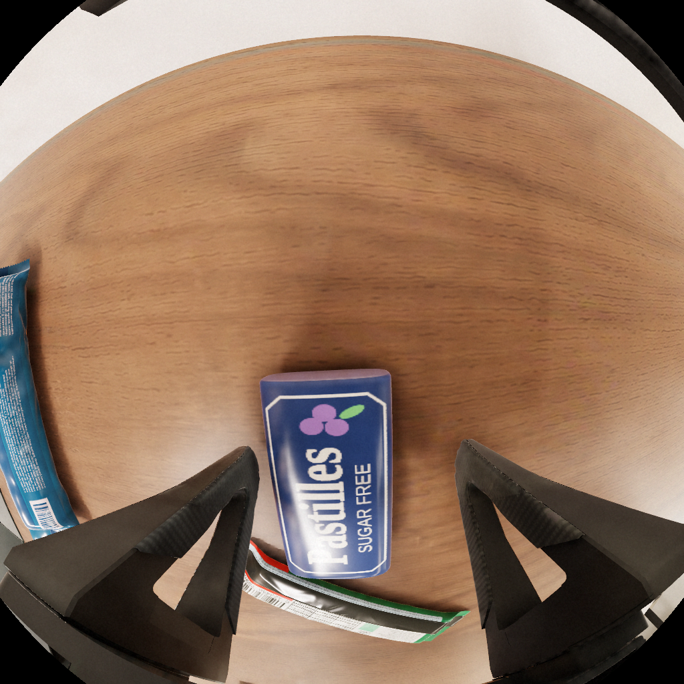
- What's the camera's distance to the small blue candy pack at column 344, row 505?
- Approx. 84 mm
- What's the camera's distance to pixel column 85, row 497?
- Approx. 111 mm
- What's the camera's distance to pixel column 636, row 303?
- Approx. 97 mm
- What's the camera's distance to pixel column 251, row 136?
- Approx. 99 mm
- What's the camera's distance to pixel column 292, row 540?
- Approx. 86 mm
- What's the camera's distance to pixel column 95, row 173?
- Approx. 102 mm
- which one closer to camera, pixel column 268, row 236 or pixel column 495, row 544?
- Pixel column 495, row 544
